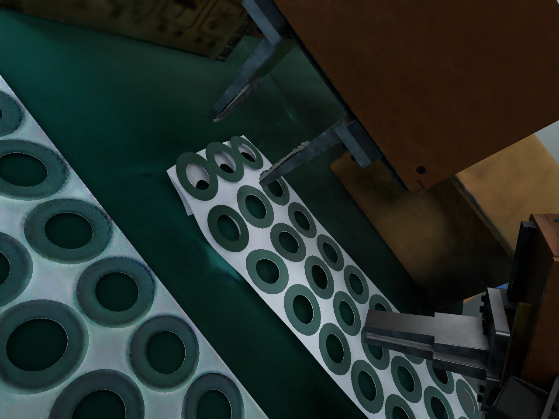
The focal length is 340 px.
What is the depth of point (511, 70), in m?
0.139
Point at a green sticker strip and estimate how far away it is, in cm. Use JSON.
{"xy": [49, 292], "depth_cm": 13.2}
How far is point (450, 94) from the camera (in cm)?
15.1
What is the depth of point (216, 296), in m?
0.185
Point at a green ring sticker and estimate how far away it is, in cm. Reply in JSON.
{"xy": [223, 174], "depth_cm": 22.8}
